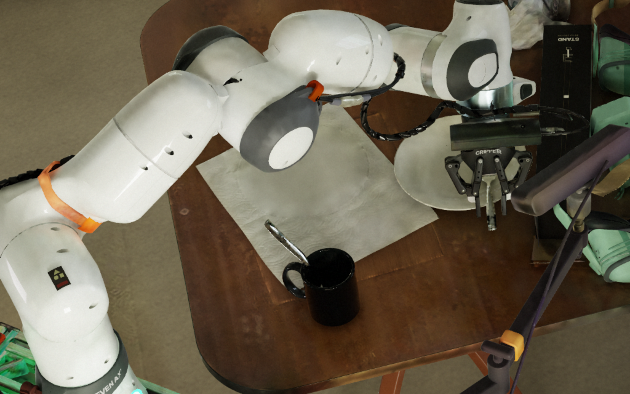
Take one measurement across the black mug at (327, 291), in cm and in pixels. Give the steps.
True span: about 12.0 cm
Edges: (310, 254), (342, 324)
Span in pixels = sqrt((342 - 310)^2 + (324 - 254)^2) = 77 px
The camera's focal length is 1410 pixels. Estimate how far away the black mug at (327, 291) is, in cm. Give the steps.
Depth = focal length * true span / span in pixels = 1410 * 12.0 / 77 = 219.7 cm
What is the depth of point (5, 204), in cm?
175.4
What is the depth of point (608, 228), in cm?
210.9
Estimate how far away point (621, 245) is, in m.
2.092
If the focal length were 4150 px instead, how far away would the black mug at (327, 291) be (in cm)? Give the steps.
Depth = focal length * true span / span in pixels = 4150 * 12.0 / 77 = 646.8 cm
